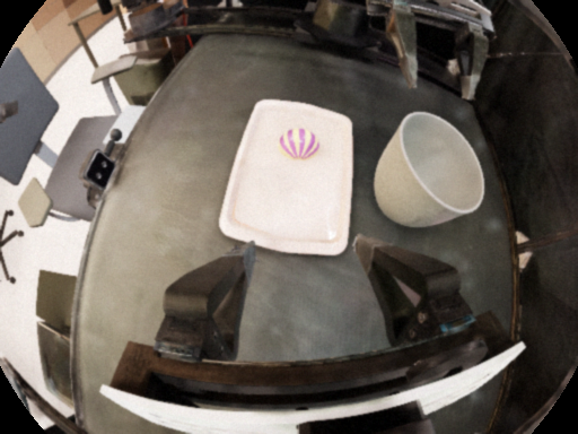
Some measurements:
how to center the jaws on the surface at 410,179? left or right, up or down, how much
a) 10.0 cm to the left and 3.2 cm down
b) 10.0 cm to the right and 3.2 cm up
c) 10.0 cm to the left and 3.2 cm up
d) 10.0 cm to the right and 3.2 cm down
b
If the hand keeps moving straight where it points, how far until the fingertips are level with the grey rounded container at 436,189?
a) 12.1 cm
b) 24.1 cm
a
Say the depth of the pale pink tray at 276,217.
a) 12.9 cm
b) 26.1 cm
b
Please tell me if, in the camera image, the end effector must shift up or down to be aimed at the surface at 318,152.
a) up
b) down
a
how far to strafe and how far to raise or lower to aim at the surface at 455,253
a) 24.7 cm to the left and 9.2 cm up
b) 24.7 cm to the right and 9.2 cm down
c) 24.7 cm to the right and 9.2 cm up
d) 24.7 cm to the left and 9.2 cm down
b
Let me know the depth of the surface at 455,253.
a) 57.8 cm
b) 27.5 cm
b
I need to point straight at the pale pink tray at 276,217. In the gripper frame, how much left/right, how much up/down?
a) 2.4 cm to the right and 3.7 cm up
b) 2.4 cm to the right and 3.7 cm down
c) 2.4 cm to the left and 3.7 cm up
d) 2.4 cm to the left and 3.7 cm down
d
